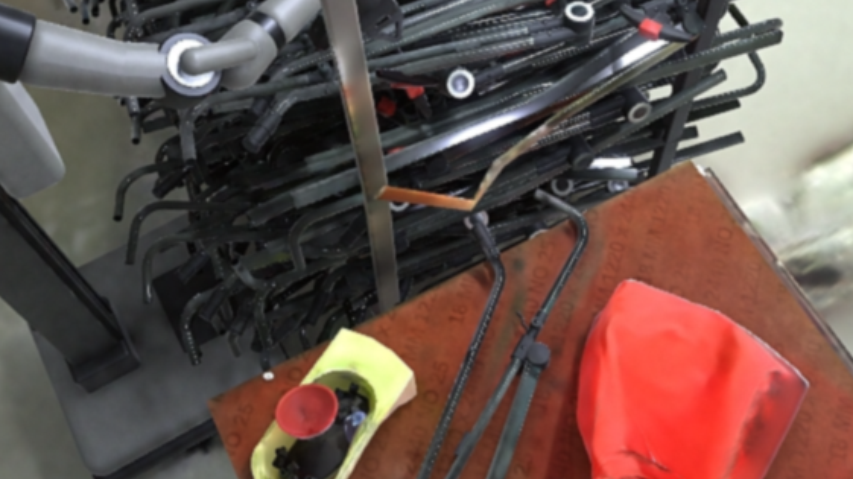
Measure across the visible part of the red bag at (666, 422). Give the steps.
Real span ~ 31.3 cm
Edge pixels: (579, 379), (766, 473)
Span in pixels = sqrt((766 - 579)**2 + (473 - 379)**2) = 209 px
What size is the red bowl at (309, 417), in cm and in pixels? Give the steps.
Real span ~ 9.7 cm
Edge pixels: (275, 411), (337, 411)
Span in pixels = 337 - 275 = 62 px
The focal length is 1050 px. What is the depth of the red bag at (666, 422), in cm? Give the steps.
Depth = focal length * real span / span in pixels = 1050 * 31.3 / 209 = 157.2 cm
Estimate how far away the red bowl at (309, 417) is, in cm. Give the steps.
Depth = focal length * real span / span in pixels = 1050 * 9.7 / 62 = 164.3 cm
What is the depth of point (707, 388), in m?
1.640
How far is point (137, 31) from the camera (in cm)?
183.2
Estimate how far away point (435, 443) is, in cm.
169.7
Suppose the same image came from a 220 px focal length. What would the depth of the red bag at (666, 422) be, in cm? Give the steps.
Depth = focal length * real span / span in pixels = 220 * 31.3 / 209 = 32.9 cm
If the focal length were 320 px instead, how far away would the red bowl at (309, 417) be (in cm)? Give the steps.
Depth = focal length * real span / span in pixels = 320 * 9.7 / 62 = 50.1 cm
